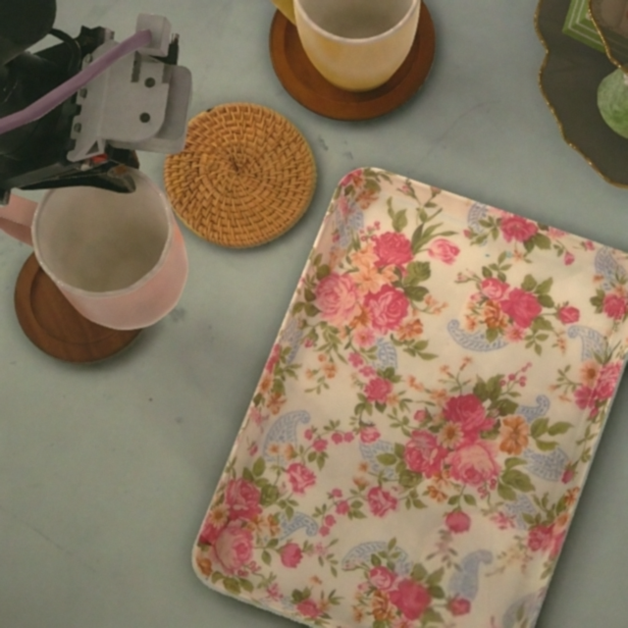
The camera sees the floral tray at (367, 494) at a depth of 4.5 feet.
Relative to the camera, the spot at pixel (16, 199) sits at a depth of 4.2 feet.
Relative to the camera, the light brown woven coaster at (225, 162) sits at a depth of 4.7 feet.
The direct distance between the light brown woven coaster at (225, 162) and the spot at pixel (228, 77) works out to 0.2 feet.
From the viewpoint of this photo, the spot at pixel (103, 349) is 4.6 feet away.
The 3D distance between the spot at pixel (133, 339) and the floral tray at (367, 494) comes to 0.6 feet.
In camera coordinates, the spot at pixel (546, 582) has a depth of 4.4 feet.
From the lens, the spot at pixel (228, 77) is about 4.8 feet away.
